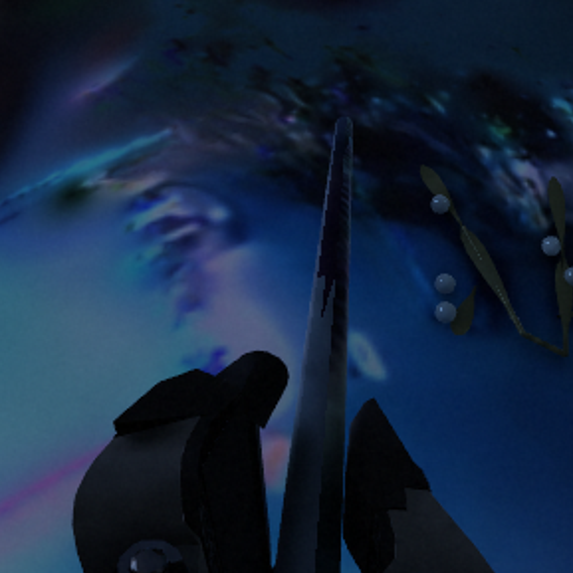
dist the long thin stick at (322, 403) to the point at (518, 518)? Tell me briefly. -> I'd say 14.8 cm.
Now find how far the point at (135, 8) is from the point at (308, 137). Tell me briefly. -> Roughly 23.1 cm.
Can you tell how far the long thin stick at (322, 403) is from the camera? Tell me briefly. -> Depth: 12.7 cm.
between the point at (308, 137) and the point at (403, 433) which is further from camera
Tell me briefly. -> The point at (308, 137).
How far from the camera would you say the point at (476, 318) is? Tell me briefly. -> I'd estimate 28.2 cm.
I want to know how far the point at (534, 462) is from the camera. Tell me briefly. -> It's about 23.8 cm away.
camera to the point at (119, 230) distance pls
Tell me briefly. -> I'd estimate 32.0 cm.
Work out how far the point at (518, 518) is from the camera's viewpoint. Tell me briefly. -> I'd say 22.4 cm.
